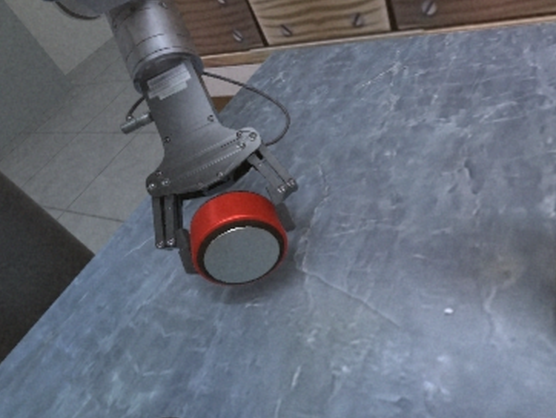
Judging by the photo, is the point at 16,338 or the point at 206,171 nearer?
the point at 206,171

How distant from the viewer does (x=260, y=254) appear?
0.28 meters

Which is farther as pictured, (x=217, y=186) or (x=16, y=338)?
(x=16, y=338)

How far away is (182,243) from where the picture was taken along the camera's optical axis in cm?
29.3

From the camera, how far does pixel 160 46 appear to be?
0.975ft

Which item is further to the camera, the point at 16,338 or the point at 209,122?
the point at 16,338

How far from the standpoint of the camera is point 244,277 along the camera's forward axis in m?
0.29

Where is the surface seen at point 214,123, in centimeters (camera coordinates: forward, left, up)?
(29.7, 4.6, 6.2)

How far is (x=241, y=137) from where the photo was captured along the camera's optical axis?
0.957ft

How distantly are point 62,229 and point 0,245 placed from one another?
0.09 m

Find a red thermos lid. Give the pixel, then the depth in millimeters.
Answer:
(238, 257), 279 millimeters

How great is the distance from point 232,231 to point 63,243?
302 millimetres

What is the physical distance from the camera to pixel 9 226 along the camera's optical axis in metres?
0.41

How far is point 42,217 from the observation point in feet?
1.51

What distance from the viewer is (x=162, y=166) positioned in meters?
0.30

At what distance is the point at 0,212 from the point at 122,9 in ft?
0.78

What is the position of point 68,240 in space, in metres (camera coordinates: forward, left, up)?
(0.488, 0.245, -0.036)
